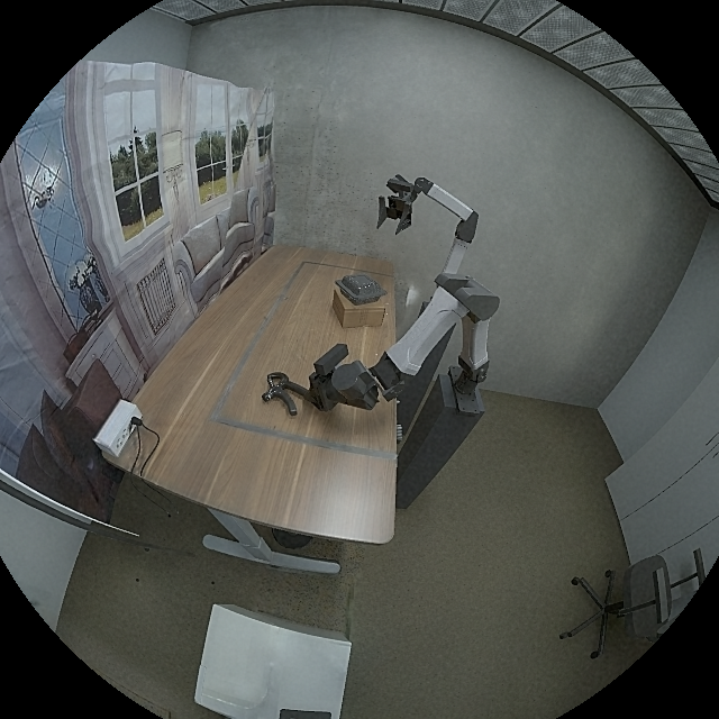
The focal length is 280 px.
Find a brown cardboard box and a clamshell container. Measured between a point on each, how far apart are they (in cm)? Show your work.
Brown cardboard box: at (357, 317), depth ~ 99.4 cm
Clamshell container: at (367, 291), depth ~ 94.1 cm
Gap in the image plane ~ 8.9 cm
Depth gap = 99.4 - 94.1 = 5.3 cm
Distance = sqrt(gap in the image plane**2 + depth gap**2) = sqrt(8.9**2 + 5.3**2) = 10.4 cm
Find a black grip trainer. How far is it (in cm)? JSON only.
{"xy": [292, 408], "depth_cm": 66.7}
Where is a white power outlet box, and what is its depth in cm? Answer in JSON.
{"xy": [114, 442], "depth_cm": 46.4}
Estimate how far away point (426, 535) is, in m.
1.257
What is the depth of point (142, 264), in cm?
55.0
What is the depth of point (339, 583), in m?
1.018
